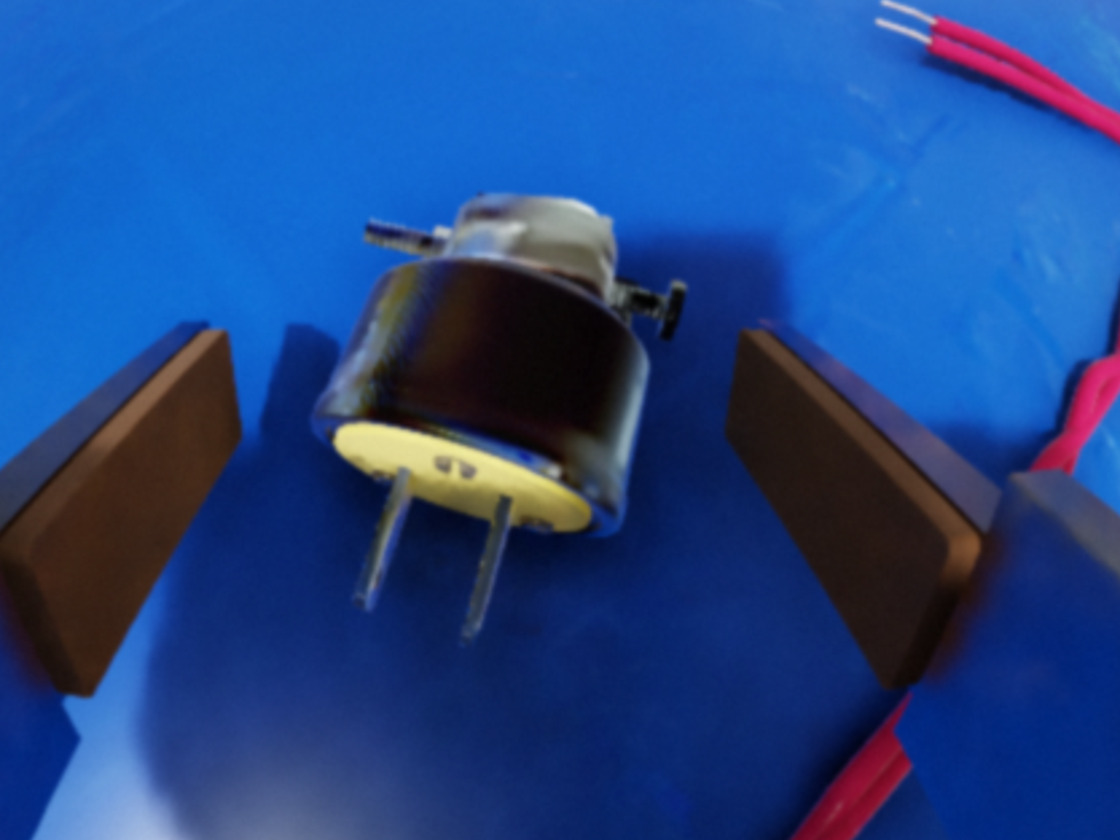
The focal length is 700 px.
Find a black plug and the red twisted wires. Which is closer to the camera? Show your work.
Black plug: pixel (474, 390), depth ≈ 6.6 cm
Red twisted wires: pixel (1056, 95), depth ≈ 12.5 cm
Compare the depths: 6.6 < 12.5
Answer: black plug
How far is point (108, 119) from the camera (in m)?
0.128
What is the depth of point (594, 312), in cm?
7.3
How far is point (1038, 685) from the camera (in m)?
0.030
